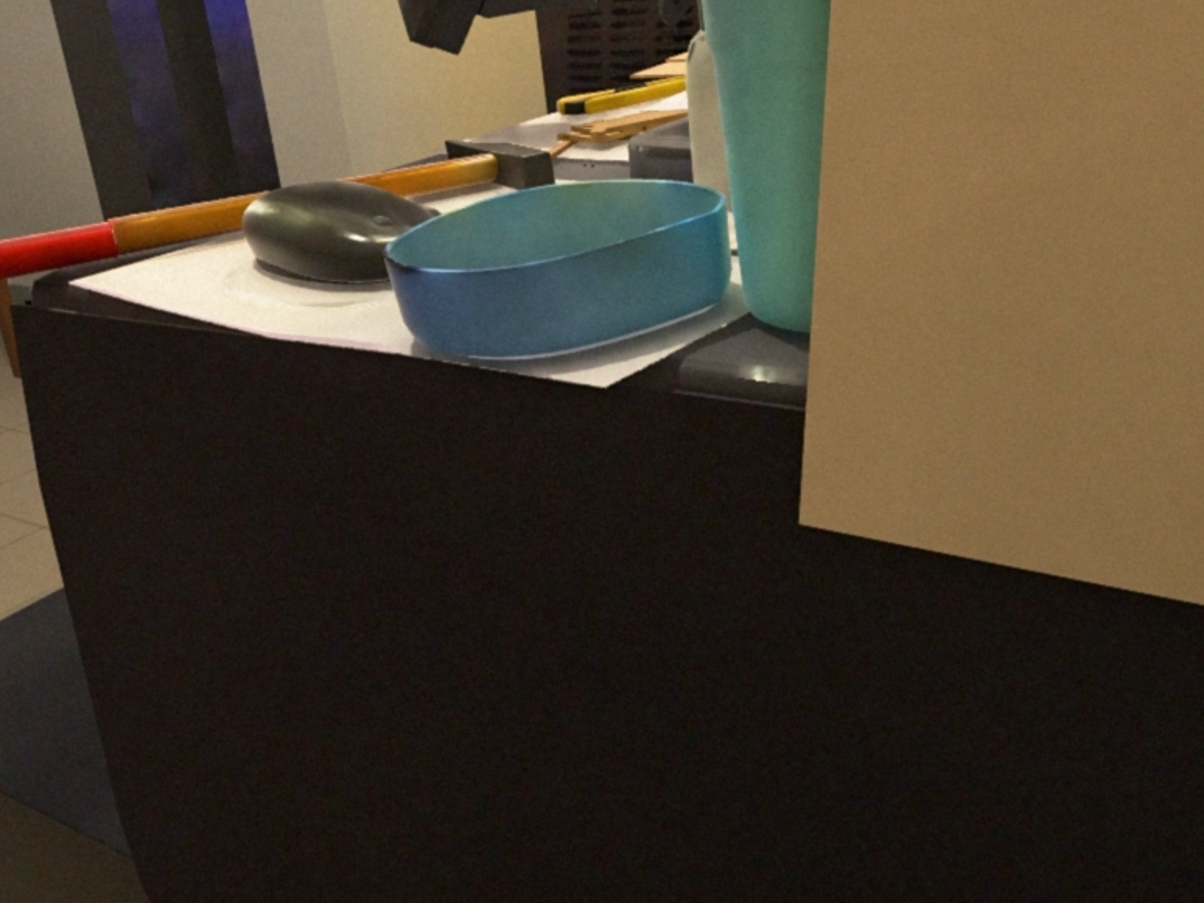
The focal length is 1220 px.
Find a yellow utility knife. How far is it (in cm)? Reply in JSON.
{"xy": [591, 100], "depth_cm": 77.2}
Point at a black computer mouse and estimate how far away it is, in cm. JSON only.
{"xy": [313, 246], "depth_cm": 43.7}
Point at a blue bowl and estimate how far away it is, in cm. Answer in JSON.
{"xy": [490, 305], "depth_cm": 34.1}
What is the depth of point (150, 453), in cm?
49.1
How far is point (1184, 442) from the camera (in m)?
0.272
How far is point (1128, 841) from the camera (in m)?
0.320
